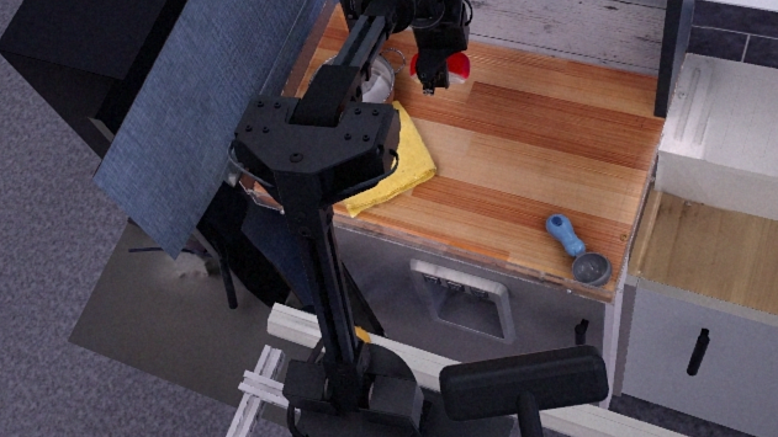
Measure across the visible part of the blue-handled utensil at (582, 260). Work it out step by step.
True span ≈ 8.1 cm
Edge pixels: (546, 224), (606, 284)
Span in pixels = √((606 - 546)² + (284 - 224)²) = 85 px
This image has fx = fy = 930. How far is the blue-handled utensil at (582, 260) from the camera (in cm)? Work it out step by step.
Distance from the camera = focal length × true span / span in pixels = 930 × 8.1 / 85 = 88.6 cm
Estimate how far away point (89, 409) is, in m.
1.63
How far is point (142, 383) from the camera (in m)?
1.62
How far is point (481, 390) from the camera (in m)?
0.51
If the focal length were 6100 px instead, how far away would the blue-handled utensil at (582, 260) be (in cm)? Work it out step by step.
Distance from the camera = focal length × true span / span in pixels = 6100 × 8.1 / 85 = 581.3 cm
